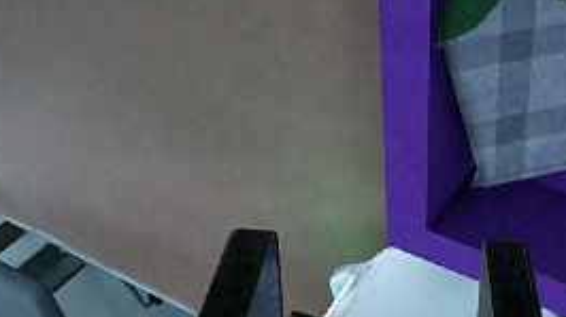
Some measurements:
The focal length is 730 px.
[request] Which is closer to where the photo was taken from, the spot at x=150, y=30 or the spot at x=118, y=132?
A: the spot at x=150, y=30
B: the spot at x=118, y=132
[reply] A
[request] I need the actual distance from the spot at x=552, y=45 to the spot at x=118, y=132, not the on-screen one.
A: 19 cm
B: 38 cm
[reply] B
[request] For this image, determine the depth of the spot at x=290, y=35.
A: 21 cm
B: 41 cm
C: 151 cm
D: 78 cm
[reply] B
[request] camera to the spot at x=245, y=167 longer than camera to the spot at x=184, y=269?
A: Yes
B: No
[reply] B
